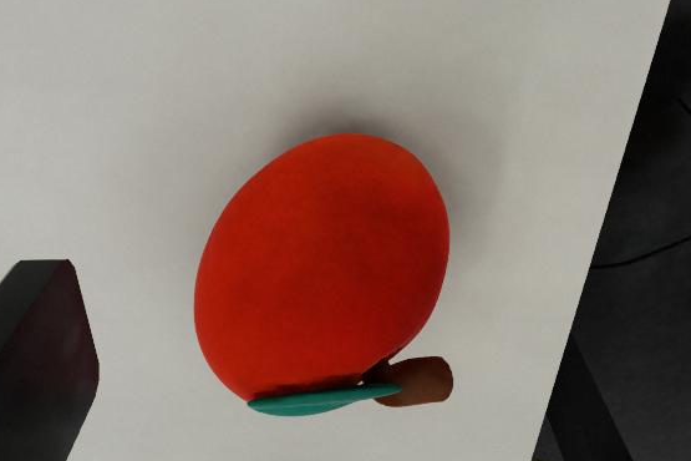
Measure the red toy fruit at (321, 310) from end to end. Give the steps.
Physical span ≈ 7.1 cm
Endpoints: (318, 138), (324, 412)
Span in the image = √((324 − 318)² + (412 − 138)²) = 274 px
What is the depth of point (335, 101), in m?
0.192
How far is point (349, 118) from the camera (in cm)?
19.4
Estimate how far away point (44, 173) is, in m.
0.202
